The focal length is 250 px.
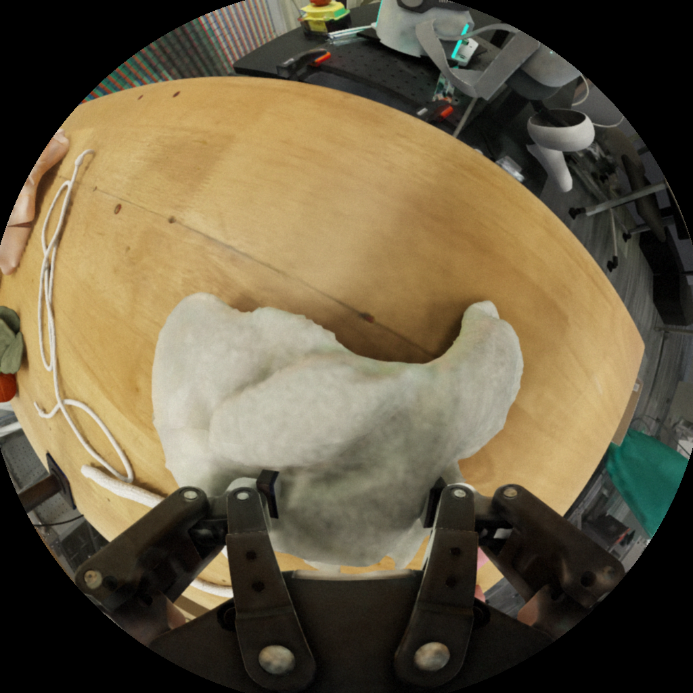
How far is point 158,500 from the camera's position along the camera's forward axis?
132mm

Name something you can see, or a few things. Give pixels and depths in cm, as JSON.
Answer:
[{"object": "headset", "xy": [465, 91], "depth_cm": 17.2}, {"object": "thin white rope", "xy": [105, 430], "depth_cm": 13.6}, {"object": "off-white cloth", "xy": [342, 478], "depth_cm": 8.7}, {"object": "controller", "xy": [556, 171], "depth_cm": 19.7}, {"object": "thick white rope", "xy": [107, 484], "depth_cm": 12.1}]

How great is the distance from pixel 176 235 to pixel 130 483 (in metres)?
0.221

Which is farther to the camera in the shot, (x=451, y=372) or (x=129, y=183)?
(x=129, y=183)

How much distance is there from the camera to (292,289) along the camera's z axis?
128 mm

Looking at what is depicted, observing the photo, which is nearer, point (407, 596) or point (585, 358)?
point (407, 596)

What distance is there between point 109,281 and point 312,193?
0.168 meters

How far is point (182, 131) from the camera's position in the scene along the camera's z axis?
0.113 meters

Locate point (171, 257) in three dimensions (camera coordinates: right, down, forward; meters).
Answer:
(-0.113, -0.057, 0.125)

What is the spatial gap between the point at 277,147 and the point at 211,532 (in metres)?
0.201

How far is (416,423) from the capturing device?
0.081m

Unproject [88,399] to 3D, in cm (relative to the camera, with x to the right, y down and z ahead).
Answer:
(-23.7, 4.9, 13.6)

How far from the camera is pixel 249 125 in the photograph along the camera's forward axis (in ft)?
0.378

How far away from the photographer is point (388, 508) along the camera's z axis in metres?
0.076

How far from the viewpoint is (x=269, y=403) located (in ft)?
0.228

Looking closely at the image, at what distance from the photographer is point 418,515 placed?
0.077 metres

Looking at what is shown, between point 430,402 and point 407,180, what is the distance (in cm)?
12.4

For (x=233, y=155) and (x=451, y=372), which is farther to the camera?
(x=233, y=155)
